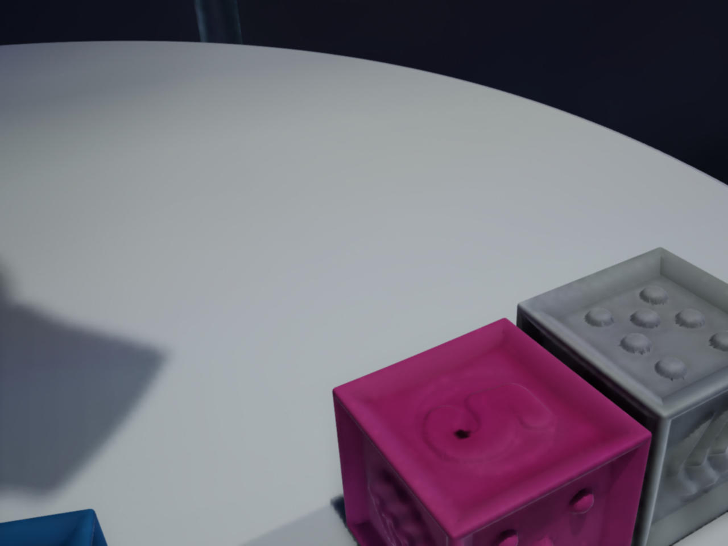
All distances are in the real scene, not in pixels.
* **direct distance pixel (147, 193)–pixel (421, 56):** 807 millimeters
* **pixel (314, 127) distance from lens:** 476 millimeters
* **range to pixel (657, 406):** 184 millimeters
* **range pixel (657, 406) to pixel (124, 494):** 157 millimeters
